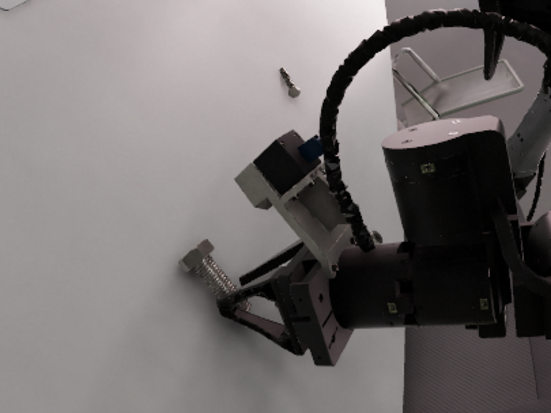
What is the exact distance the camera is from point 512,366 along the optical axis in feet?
1.48

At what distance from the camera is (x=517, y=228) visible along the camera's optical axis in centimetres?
24.1

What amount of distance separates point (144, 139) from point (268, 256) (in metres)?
0.16

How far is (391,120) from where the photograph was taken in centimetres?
94.1

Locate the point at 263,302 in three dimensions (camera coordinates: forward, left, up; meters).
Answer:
(0.417, 0.011, -0.083)

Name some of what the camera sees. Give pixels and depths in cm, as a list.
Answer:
- large silver bolt (211, 277): 37.3 cm

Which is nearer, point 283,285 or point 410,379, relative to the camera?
point 283,285

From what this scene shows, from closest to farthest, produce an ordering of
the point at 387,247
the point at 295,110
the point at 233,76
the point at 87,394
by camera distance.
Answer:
the point at 87,394 < the point at 387,247 < the point at 233,76 < the point at 295,110

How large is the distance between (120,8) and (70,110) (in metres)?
0.23

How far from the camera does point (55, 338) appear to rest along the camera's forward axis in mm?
277

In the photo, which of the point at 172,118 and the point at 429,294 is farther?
the point at 172,118

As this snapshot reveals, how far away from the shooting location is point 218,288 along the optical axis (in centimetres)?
37.4

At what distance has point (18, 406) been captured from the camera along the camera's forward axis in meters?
0.24

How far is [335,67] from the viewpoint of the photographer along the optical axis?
917mm

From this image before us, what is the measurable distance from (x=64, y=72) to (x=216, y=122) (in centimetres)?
17.8

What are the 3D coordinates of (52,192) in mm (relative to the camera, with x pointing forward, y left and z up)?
(343, 168, 14)

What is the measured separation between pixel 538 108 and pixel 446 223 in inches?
20.71

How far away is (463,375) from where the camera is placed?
1.573ft
